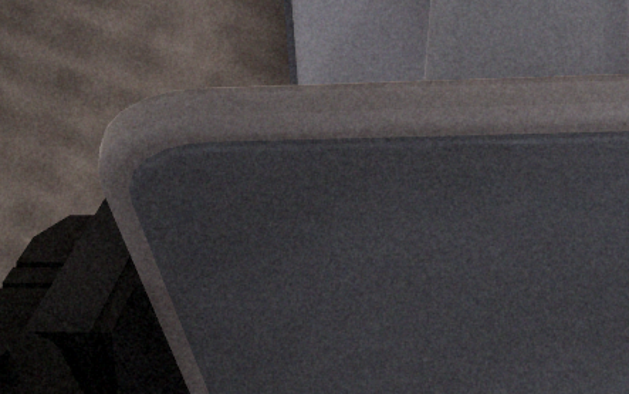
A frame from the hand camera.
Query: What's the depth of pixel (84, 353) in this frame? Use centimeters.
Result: ~12.2 cm.
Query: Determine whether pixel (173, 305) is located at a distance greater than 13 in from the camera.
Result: No.
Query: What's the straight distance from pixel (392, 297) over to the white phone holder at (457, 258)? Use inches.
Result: ~0.3 in.
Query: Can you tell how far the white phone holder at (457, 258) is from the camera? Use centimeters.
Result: ~12.3 cm.
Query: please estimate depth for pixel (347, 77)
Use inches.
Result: ~8.8 in.
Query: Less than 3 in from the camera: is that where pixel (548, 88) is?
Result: No.
